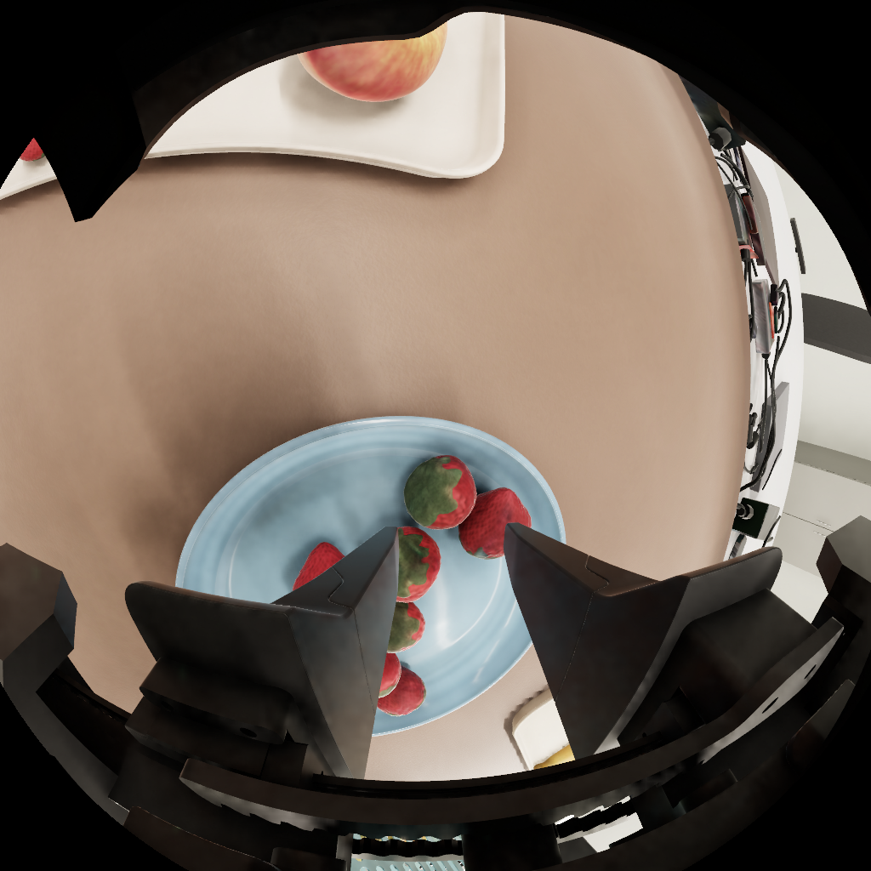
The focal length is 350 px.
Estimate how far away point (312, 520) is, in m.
0.143
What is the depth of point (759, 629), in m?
0.029
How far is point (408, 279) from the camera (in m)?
0.143
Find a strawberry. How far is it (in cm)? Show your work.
Pixel: (446, 477)
Endpoints: (407, 510), (472, 477)
Size in pixels = sqrt((472 - 407)^2 + (510 - 477)^2) = 73 px
True size: about 3.0 cm
Depth = focal length * true size / size in pixels = 350 * 3.0 / 73 = 14.4 cm
